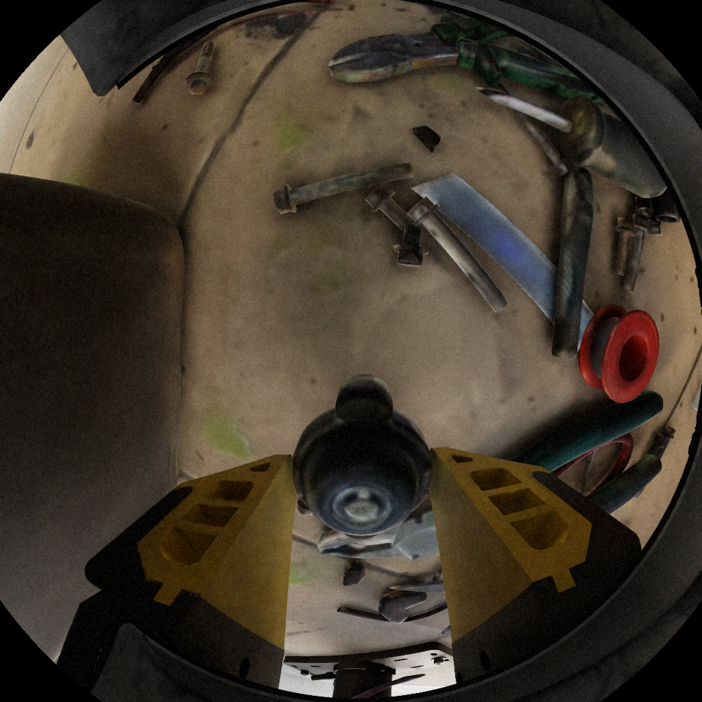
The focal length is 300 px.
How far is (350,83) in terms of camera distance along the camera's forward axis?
90 millimetres

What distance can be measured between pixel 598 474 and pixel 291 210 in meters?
0.210

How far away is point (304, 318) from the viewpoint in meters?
0.117

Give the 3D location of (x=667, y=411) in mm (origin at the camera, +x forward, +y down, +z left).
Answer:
(107, 38, -199)

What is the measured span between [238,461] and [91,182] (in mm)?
190

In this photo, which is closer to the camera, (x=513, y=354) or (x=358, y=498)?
(x=358, y=498)

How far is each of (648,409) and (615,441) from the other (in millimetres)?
25

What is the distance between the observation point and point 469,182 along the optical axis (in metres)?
0.097

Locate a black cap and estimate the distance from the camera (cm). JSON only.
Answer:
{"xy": [391, 460], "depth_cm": 7.5}

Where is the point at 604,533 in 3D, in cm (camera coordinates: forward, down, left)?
(3.3, 3.3, -4.7)

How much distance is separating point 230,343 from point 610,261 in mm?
179

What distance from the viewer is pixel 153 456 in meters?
0.103

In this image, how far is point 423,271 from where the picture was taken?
108mm

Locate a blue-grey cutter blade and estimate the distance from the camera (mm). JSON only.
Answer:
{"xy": [527, 275], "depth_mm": 101}

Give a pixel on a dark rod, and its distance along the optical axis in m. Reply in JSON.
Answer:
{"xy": [578, 230], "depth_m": 0.084}

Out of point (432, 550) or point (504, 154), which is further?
point (432, 550)

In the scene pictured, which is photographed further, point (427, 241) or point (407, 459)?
point (427, 241)

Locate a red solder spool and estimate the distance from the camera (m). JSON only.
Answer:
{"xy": [615, 345], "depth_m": 0.086}

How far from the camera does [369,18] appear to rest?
0.078 metres

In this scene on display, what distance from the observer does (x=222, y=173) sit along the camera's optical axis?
0.344ft

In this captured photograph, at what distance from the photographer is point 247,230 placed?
11.0 cm
